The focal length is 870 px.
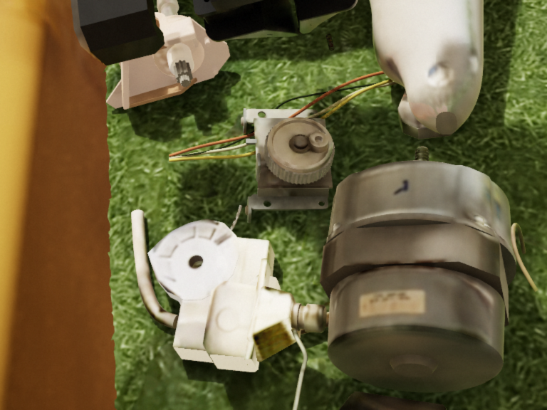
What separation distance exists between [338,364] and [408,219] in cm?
7.2

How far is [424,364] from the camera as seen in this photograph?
0.356 metres

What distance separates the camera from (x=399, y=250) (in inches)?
13.85

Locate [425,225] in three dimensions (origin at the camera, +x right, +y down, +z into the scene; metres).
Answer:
(0.062, 0.009, 0.354)

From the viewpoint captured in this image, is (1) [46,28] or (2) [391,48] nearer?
(2) [391,48]

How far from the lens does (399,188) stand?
0.363 m

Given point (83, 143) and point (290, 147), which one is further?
point (83, 143)

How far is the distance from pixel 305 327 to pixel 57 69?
39.0 cm

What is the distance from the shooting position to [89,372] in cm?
64.7

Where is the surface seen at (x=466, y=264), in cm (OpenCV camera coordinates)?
(7.6, 2.3, 34.2)

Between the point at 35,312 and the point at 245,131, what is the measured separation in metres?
0.199

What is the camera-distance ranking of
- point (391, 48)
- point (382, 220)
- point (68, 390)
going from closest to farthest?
point (382, 220), point (391, 48), point (68, 390)

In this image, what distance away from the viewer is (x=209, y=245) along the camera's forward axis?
44.2 centimetres

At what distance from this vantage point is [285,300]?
390 mm

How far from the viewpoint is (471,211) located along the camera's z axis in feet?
1.170

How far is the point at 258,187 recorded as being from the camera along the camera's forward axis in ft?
1.503

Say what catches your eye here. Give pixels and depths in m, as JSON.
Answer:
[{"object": "white mechanical component", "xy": [223, 316], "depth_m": 0.403}, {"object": "gear mechanism", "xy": [294, 168], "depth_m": 0.438}, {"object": "grey motor", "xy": [429, 267], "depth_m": 0.346}, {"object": "bent white tube", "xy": [138, 236], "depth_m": 0.465}]

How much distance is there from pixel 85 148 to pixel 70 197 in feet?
0.212
